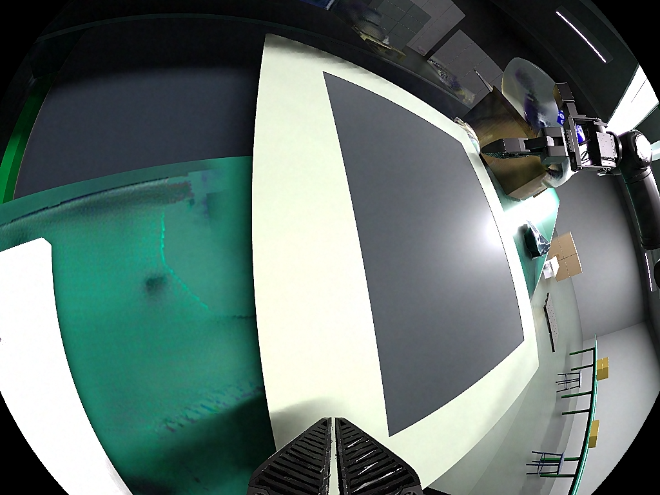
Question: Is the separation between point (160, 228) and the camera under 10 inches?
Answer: Yes

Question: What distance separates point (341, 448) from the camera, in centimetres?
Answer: Approximately 7.6 centimetres.

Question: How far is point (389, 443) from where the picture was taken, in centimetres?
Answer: Somewhere near 13.5 centimetres.

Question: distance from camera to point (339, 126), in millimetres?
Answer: It's about 229 millimetres away.

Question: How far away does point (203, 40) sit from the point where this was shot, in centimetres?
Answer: Around 25.6 centimetres.

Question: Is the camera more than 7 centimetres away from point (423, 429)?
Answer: Yes

